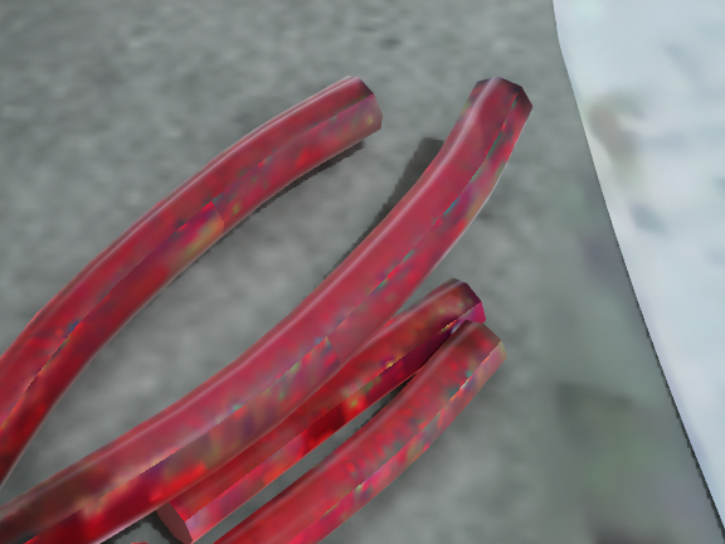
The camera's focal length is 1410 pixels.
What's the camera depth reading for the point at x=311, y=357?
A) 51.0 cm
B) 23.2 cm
B) 23.2 cm
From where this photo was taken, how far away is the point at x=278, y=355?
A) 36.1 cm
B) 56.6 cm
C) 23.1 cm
C) 23.1 cm
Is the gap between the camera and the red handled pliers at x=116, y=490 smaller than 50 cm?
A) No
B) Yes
B) Yes
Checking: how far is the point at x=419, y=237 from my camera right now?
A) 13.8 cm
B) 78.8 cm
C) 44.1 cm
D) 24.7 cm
D) 24.7 cm
